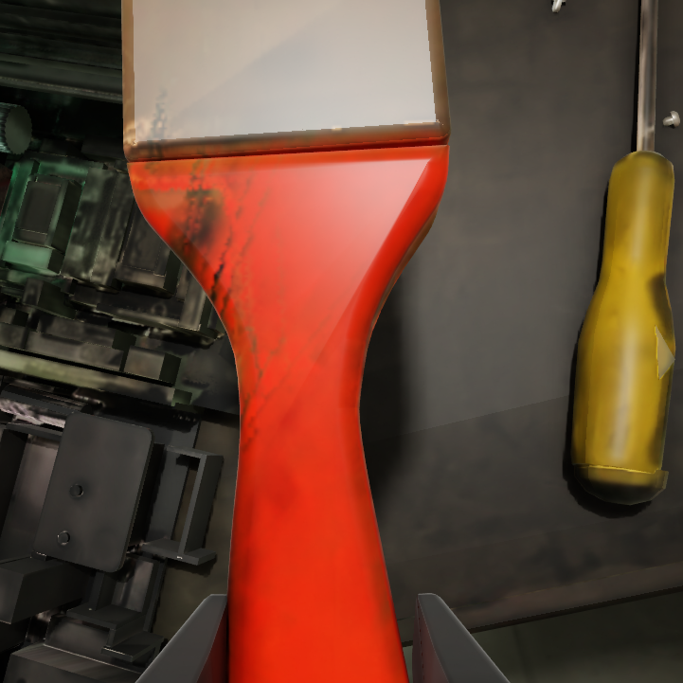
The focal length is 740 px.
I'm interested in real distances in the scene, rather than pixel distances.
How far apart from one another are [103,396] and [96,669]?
0.09m

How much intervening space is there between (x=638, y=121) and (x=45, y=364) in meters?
0.20

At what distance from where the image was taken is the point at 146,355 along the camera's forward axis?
22.7cm

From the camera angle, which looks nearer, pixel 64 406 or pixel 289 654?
pixel 289 654

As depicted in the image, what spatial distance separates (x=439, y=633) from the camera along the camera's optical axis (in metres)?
0.09

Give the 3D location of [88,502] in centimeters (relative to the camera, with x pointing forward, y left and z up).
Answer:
(22.6, 7.7, -4.9)

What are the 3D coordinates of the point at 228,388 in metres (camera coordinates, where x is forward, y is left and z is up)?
(0.236, 0.036, -0.015)

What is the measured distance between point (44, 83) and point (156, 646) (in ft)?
0.58

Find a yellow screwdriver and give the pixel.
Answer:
[628,422]

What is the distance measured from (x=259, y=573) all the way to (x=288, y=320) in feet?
0.11

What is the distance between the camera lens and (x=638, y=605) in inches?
35.04

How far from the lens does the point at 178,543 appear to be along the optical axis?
0.796 ft

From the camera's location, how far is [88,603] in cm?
22.9

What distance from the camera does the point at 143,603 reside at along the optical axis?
0.780 feet

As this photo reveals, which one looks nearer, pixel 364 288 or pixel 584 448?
pixel 364 288

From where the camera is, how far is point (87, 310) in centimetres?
24.7

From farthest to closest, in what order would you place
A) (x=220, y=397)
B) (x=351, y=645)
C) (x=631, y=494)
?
1. (x=220, y=397)
2. (x=631, y=494)
3. (x=351, y=645)

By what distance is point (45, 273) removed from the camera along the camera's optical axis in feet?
0.78
